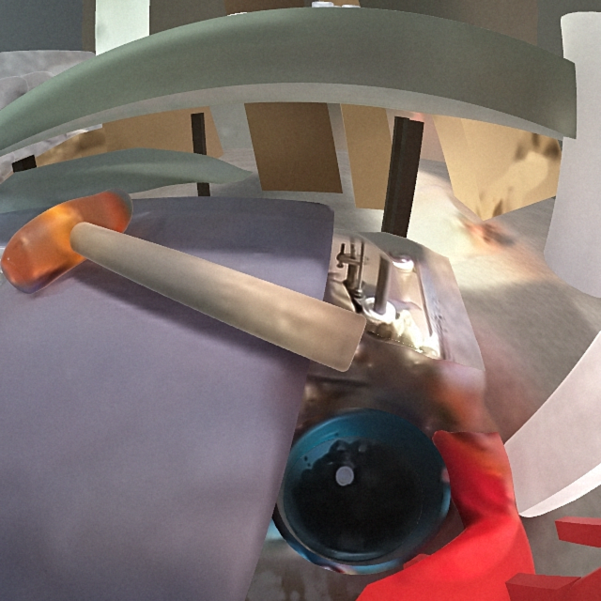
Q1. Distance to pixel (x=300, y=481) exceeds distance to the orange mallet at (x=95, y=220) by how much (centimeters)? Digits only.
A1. 21.9

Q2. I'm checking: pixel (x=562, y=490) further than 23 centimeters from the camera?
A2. Yes

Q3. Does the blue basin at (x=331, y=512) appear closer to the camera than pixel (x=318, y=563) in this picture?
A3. No

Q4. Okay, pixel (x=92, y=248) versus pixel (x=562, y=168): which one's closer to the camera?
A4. pixel (x=562, y=168)

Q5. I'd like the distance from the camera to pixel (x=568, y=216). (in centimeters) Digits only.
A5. 14.1

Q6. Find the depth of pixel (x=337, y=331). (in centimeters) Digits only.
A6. 13.7

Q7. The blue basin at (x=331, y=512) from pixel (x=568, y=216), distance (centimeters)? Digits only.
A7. 47.1

